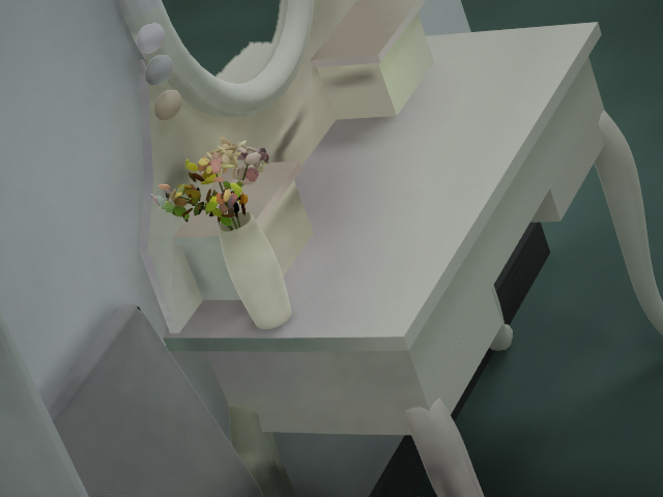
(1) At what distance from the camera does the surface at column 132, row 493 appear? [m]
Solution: 3.54 meters
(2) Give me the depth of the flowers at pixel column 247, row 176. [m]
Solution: 3.61 meters
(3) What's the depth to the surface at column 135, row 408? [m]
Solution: 3.59 meters
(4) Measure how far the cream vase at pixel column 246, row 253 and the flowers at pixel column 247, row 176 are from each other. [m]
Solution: 0.12 meters
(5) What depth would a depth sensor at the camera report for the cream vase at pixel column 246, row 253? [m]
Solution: 3.64 meters
